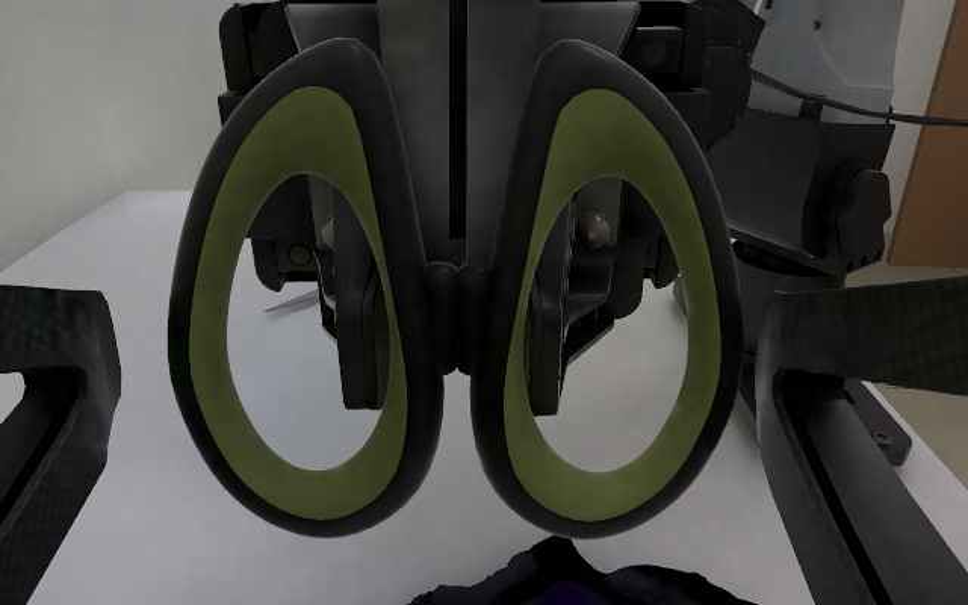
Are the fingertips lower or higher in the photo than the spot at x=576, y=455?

In the photo, the fingertips appear higher than the spot at x=576, y=455.

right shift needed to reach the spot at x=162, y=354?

Nope

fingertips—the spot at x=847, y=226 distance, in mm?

It's 302 millimeters.

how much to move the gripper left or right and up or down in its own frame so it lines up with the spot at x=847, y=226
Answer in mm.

Go 176 millimeters right and 43 millimeters down.

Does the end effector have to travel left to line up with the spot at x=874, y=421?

Nope

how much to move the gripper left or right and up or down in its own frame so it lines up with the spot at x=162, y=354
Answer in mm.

You'd move 193 millimeters left and 145 millimeters down.

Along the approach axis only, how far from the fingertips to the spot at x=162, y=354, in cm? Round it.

Something like 32 centimeters.

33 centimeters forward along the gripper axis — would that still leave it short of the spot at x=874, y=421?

Nope

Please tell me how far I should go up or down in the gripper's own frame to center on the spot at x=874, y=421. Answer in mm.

You'd move 140 millimeters down.

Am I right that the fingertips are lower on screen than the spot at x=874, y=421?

Nope.

